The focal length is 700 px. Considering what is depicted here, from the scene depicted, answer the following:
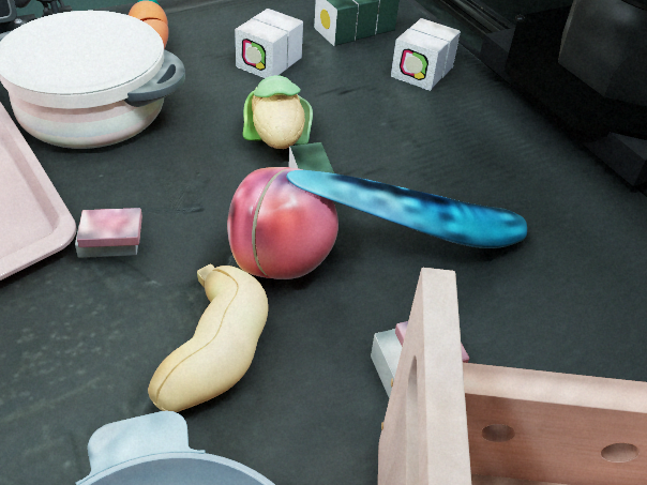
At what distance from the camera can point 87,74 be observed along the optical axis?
485mm

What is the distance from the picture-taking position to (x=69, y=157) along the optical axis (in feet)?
1.631

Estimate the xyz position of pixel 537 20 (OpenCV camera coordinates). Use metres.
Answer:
(0.187, -0.194, 0.604)

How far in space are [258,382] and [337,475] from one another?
0.064m

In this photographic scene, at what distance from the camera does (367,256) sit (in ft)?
1.470

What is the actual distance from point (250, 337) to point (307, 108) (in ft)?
0.705

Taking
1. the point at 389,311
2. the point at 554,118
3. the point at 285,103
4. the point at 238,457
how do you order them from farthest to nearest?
the point at 554,118
the point at 285,103
the point at 389,311
the point at 238,457

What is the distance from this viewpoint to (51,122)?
0.479 m

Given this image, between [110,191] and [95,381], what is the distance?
0.150 m

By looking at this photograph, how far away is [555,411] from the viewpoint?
29.8 centimetres

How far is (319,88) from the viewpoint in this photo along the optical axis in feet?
1.898

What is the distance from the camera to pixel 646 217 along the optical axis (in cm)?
48.8

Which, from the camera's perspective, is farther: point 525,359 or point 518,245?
point 518,245

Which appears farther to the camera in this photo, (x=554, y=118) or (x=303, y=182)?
(x=554, y=118)

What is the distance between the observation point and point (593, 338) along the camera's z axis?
0.414m

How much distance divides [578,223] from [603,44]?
13.8 cm

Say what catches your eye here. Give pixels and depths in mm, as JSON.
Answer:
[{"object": "long blue toy", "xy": [491, 228], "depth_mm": 440}, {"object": "white round pot", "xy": [103, 119], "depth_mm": 482}, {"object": "white round container", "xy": [94, 42], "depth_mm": 515}]

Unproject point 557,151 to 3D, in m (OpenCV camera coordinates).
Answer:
(0.179, -0.070, 0.536)
